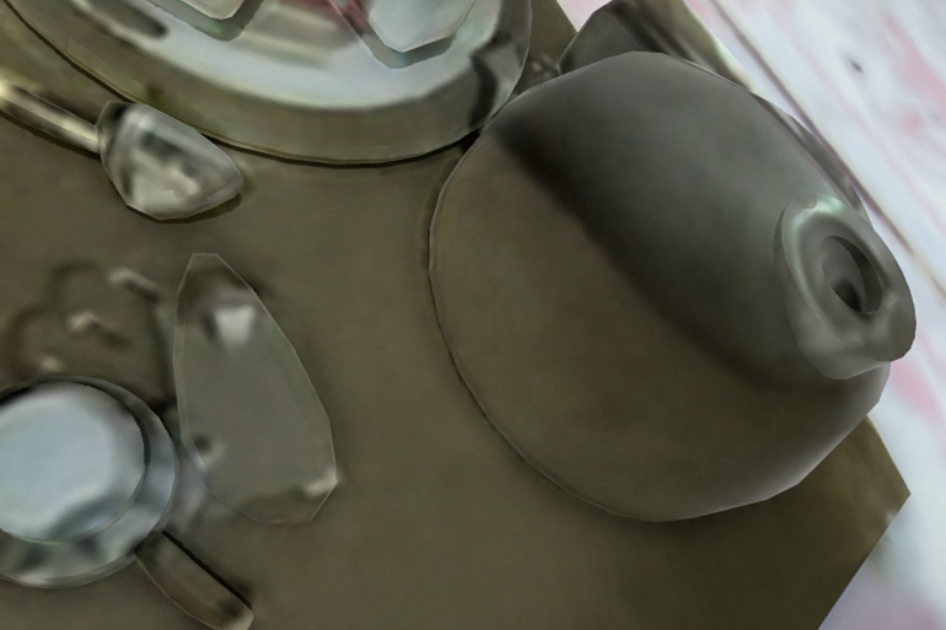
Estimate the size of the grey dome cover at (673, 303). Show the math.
Actual size ≈ 8.3 cm
Endpoints: (496, 115), (821, 459)
Size in the image = √((821 - 496)² + (459 - 115)²) = 473 px
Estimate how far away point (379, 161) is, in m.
0.126
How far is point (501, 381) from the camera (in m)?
0.110
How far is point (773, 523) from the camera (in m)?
0.138
